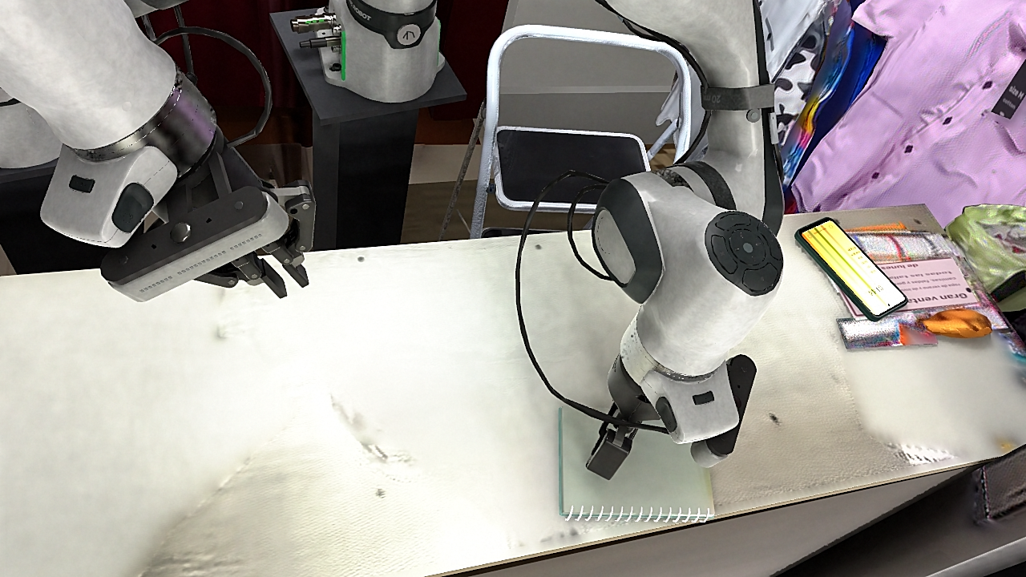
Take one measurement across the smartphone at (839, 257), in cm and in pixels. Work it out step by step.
Real size ≈ 17.1 cm
Opposite edges: (808, 224), (892, 313)
Size in the image = sqrt((892 - 808)^2 + (313 - 224)^2) = 122 px
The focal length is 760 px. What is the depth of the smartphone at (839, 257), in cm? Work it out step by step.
Distance = focal length * real size / size in the image = 760 * 17.1 / 122 = 106.5 cm
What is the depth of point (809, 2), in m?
1.444
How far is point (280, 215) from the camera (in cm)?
51.3
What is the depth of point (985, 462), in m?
0.983
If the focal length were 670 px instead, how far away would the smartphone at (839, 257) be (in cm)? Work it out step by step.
Distance = focal length * real size / size in the image = 670 * 17.1 / 122 = 93.9 cm
